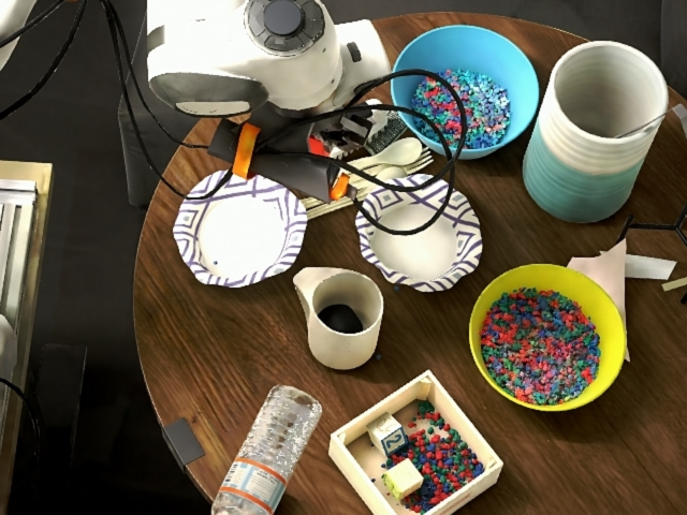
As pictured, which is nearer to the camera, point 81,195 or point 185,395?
point 185,395

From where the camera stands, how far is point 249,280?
1.93m

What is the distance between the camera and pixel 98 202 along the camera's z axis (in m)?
3.17

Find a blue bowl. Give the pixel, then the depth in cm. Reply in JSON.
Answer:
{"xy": [429, 49], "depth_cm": 207.6}

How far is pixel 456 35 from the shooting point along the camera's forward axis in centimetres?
207.5

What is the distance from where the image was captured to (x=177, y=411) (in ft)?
6.24

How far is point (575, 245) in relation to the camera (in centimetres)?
201.9

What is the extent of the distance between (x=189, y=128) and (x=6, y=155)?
0.48 metres

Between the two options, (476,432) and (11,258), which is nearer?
(476,432)

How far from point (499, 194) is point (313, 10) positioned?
0.57 metres

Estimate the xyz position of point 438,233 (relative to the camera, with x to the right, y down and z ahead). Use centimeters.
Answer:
(11.2, -2.8, 201.5)

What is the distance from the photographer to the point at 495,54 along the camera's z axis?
2080 millimetres

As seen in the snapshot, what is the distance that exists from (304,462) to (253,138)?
0.40m

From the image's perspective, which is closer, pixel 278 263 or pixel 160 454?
pixel 278 263

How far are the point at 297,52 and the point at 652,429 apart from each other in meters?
0.67

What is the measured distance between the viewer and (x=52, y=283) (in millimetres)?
3087

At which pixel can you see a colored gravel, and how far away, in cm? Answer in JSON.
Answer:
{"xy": [529, 343], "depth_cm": 193.8}

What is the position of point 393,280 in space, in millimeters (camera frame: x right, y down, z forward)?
(56, 26, 1942)

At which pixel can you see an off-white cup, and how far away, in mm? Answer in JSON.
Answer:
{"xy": [351, 347], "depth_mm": 1866}

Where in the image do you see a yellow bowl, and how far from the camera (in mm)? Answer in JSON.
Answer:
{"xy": [615, 327], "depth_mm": 1911}

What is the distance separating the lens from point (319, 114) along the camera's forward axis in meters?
1.67
